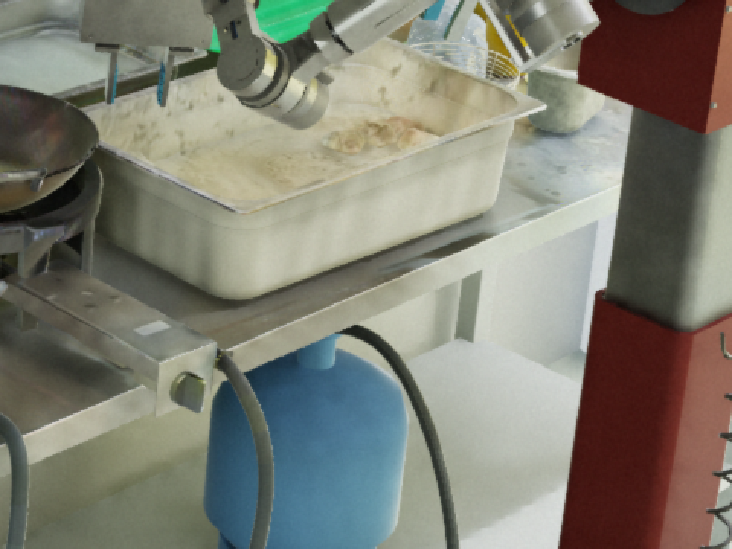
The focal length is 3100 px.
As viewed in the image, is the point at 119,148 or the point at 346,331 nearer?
the point at 119,148

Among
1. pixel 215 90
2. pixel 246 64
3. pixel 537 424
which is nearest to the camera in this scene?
pixel 246 64

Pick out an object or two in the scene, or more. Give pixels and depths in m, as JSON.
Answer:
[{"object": "wok", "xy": [9, 131], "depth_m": 3.537}, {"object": "gas hose", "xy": [267, 468], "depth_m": 3.297}]

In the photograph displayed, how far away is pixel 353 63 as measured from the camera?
12.861 feet

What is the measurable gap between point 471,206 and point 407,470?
34.98 inches

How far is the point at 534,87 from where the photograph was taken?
13.203 feet

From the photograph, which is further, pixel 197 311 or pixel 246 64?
pixel 197 311

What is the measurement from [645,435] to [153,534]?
1.004 metres

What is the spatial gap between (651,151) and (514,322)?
5.654 feet

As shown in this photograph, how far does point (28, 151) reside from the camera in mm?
3517

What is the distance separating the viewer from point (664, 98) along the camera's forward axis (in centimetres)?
331.9

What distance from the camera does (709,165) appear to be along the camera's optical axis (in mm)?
3396

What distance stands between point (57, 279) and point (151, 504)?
107.7 cm

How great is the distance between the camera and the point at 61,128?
138.20 inches

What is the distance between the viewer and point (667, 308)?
3487 mm

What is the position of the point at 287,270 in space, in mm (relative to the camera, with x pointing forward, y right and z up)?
(3527, -89, 4)

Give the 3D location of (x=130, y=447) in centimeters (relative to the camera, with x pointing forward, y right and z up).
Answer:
(446.1, -33.8, -24.9)

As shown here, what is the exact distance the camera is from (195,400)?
3.241 meters
